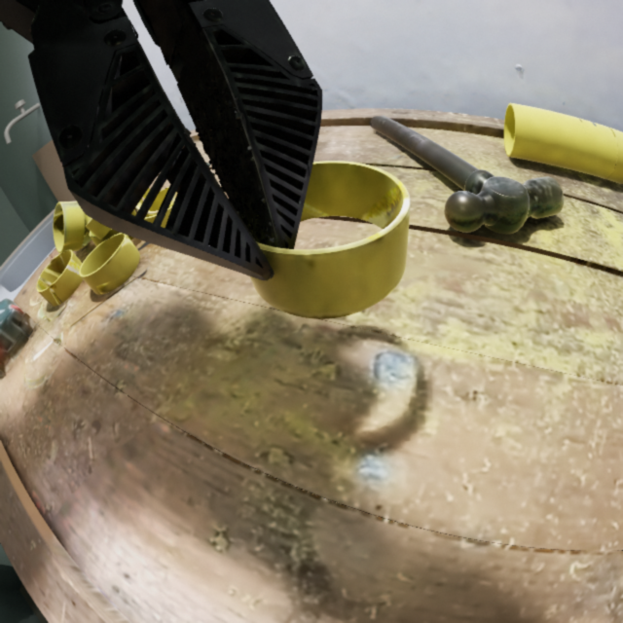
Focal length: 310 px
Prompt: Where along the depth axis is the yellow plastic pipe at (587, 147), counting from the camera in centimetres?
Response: 16 centimeters

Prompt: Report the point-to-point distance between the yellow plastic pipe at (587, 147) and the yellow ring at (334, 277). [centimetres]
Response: 28 centimeters

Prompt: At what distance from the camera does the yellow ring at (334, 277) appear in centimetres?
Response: 7 centimeters

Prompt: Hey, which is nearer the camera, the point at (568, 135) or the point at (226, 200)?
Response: the point at (226, 200)

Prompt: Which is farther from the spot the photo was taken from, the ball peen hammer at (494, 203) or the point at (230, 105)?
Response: the ball peen hammer at (494, 203)

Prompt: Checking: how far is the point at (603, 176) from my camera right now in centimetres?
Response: 18 centimeters

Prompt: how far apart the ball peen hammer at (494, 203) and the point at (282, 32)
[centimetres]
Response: 14 centimeters

